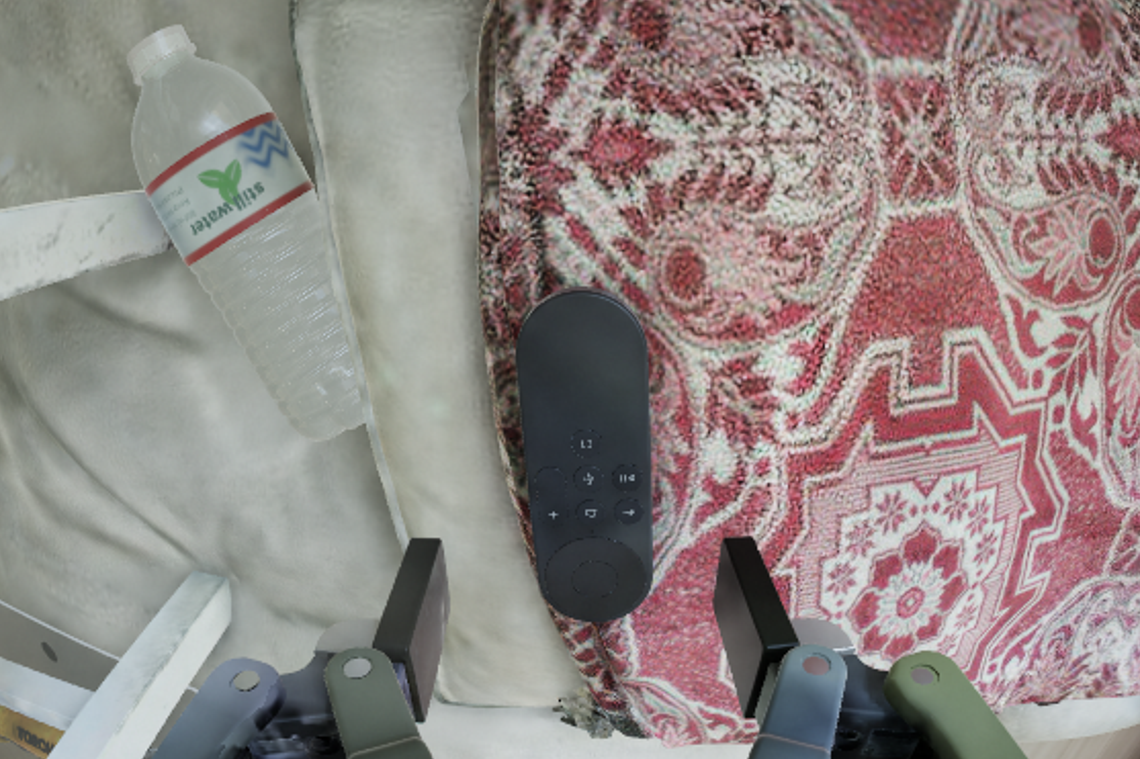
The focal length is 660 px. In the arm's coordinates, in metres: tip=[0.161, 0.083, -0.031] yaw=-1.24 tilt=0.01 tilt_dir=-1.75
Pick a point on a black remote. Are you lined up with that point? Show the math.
Black remote: at (594, 346)
Where the gripper would land: (579, 459)
Error right in the image ≈ 0.004 m
Error up in the image ≈ 0.034 m
Image right, in the arm's axes = (cos(yaw), sin(yaw)) = (cos(-1.24), sin(-1.24)) = (0.325, -0.946)
Image up, in the arm's axes = (-sin(yaw), cos(yaw)) = (0.946, 0.325)
Move = error right × image right + error up × image up = 0.004 × (0.325, -0.946) + 0.034 × (0.946, 0.325) = (0.033, 0.007) m
Goal = tip + move = (0.161, 0.083) + (0.033, 0.007) = (0.194, 0.090) m
Distance to move = √(0.033² + 0.007²) = 0.034 m
Lined up (within 0.02 m)? 0.034 ≥ 0.02, so no
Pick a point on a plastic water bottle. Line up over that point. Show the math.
Plastic water bottle: at (248, 197)
Where the gripper would land: (579, 459)
Error right in the image ≈ -0.127 m
Error up in the image ≈ 0.074 m
Image right, in the arm's axes = (cos(yaw), sin(yaw)) = (cos(-1.24), sin(-1.24)) = (0.325, -0.946)
Image up, in the arm's axes = (-sin(yaw), cos(yaw)) = (0.946, 0.325)
Move = error right × image right + error up × image up = -0.127 × (0.325, -0.946) + 0.074 × (0.946, 0.325) = (0.029, 0.144) m
Goal = tip + move = (0.161, 0.083) + (0.029, 0.144) = (0.190, 0.227) m
Distance to move = √(0.029² + 0.144²) = 0.147 m
Already lined up (within 0.02 m)? 0.147 ≥ 0.02, so no
